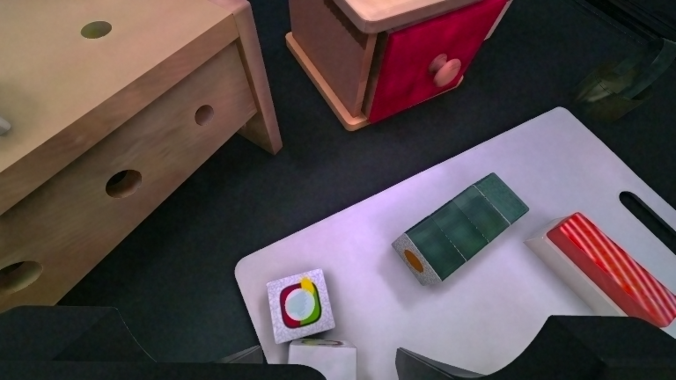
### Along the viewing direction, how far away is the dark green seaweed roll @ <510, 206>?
18.1 cm.

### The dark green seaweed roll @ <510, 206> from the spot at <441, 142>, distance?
9.8 cm.

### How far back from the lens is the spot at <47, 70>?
10.2 cm.

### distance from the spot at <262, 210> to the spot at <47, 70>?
14.1 cm.

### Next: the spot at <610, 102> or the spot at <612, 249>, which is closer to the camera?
The spot at <612, 249>.

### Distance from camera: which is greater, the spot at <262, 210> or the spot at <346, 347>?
The spot at <262, 210>.

